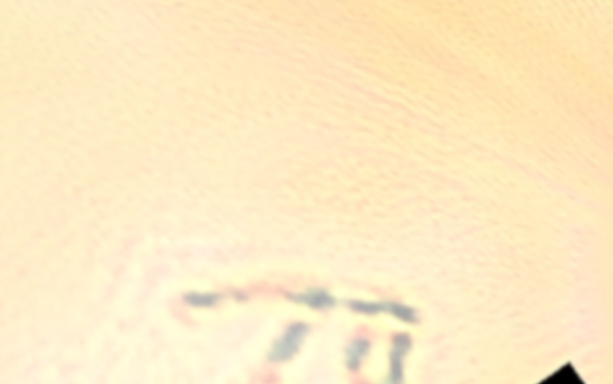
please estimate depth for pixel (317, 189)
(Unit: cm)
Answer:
Depth: 33.7 cm.
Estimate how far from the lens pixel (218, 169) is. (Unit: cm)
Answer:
Roughly 33.4 cm.
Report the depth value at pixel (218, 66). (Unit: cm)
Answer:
About 35.0 cm from the camera.
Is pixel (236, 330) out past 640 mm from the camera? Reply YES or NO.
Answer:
NO
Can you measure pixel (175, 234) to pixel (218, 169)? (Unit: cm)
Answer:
roughly 2.1 cm
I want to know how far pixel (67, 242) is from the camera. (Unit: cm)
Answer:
31.4 cm or so.
